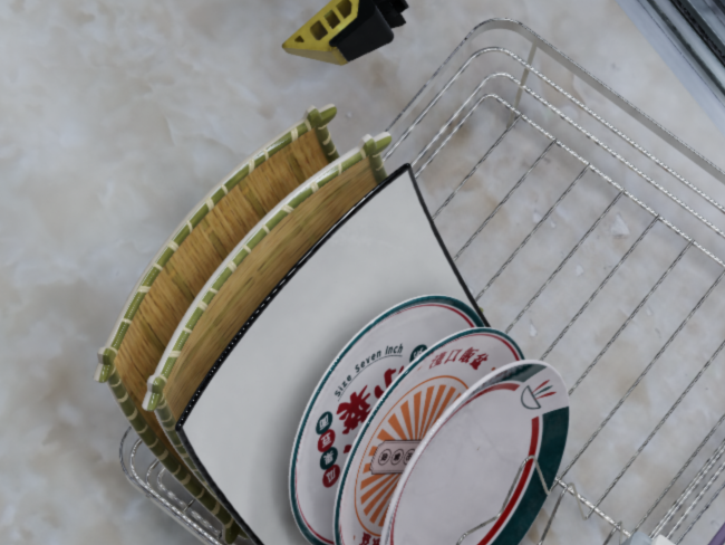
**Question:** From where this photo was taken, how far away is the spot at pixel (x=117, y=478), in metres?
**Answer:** 1.62

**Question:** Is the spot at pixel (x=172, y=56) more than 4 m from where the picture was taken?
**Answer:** No.

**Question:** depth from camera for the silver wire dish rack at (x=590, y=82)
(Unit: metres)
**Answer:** 1.60

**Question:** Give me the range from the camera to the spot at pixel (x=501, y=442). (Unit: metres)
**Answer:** 1.54

